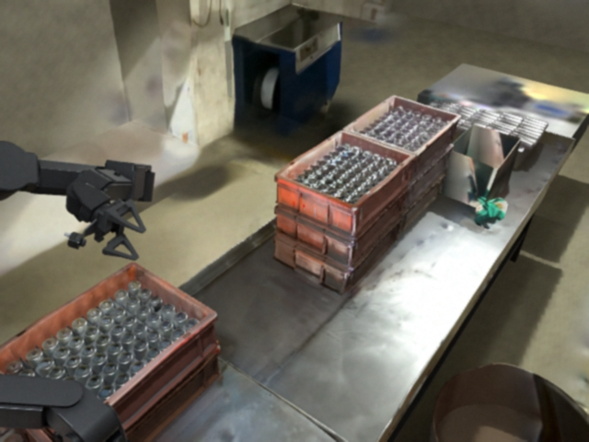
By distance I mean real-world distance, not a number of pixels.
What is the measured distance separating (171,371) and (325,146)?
0.965m

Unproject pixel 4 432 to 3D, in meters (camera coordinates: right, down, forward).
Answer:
(-0.567, 0.413, 0.997)

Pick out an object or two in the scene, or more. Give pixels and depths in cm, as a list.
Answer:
- red crate (297, 196): 162.6 cm
- grey cylinder (109, 375): 109.4 cm

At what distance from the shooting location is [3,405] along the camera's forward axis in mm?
749

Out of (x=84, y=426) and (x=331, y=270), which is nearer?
(x=84, y=426)

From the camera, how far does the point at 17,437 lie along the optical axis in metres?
0.987

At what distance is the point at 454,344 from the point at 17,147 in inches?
71.03

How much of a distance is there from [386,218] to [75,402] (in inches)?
49.00

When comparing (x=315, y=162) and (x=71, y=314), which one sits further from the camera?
(x=315, y=162)

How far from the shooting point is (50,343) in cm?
116.1

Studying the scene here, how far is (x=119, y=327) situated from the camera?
1.197 metres

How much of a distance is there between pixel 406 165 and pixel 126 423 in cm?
113.1

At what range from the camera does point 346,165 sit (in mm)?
1752

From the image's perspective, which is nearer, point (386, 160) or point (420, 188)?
point (386, 160)

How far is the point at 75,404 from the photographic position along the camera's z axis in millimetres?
783

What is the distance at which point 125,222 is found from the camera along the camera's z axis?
3.600 feet

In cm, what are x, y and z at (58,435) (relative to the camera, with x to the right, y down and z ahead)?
(-39.8, 36.1, 86.0)

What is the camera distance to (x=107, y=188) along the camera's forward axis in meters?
1.191
